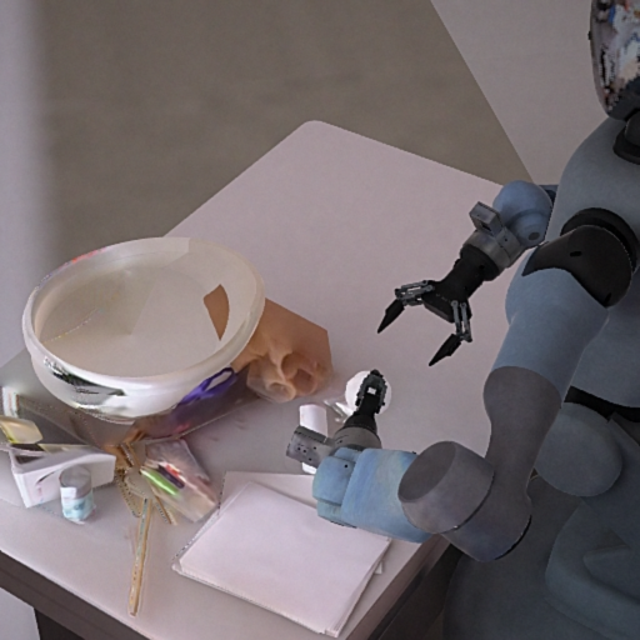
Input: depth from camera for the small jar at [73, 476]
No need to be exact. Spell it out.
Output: six feet
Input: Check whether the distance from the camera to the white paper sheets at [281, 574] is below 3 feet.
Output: no
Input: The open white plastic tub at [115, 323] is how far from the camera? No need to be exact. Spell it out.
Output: seven feet
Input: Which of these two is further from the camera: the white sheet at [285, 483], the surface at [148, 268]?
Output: the surface at [148, 268]
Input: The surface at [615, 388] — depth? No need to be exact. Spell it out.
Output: six feet
